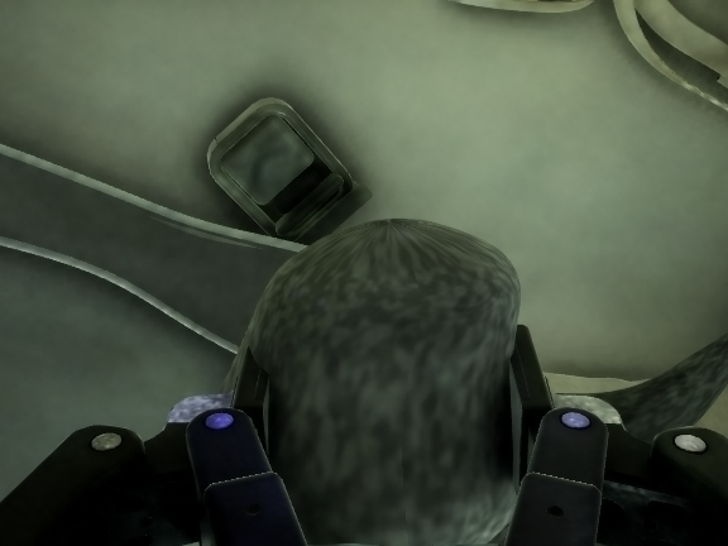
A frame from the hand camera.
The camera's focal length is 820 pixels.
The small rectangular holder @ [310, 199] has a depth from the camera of 12 inches.
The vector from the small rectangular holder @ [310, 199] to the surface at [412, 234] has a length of 6 inches.
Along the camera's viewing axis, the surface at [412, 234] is 7 inches out.
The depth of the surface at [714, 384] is 8 inches.
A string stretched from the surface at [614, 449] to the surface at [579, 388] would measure 8 inches.
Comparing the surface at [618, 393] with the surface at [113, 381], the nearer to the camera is the surface at [618, 393].
